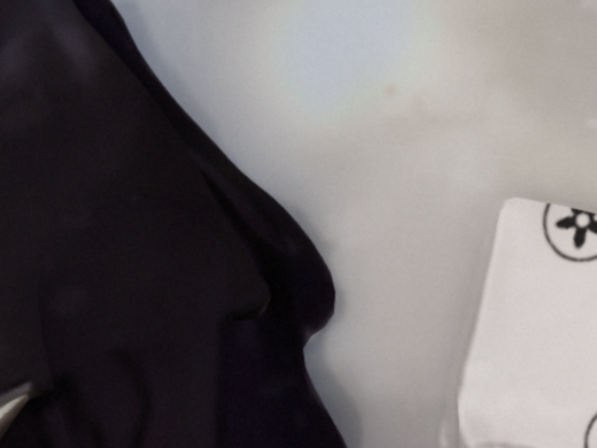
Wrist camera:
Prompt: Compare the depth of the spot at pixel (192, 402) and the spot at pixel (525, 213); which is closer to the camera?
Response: spot at pixel (192, 402)

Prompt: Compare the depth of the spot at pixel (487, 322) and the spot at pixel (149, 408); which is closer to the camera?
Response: spot at pixel (149, 408)

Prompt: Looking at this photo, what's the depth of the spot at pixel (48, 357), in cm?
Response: 23

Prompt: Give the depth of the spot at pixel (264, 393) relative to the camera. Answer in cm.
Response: 26

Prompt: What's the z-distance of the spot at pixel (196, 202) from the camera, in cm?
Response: 25

